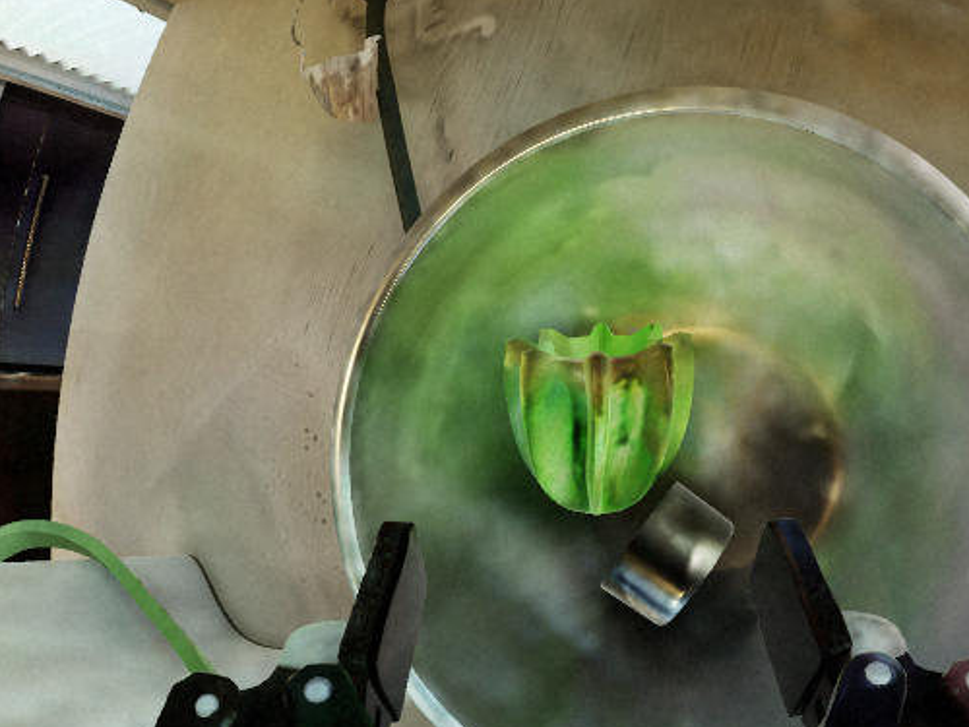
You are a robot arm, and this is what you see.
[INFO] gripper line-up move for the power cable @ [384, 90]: left: 7.7 cm, up: 9.0 cm
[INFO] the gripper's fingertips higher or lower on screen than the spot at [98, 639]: higher
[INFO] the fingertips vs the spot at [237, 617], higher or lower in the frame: higher
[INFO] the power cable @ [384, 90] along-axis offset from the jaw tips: 14.7 cm
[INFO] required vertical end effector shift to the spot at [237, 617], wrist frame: down: 17.8 cm
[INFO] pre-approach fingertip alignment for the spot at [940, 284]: right: 9.1 cm, up: 5.1 cm
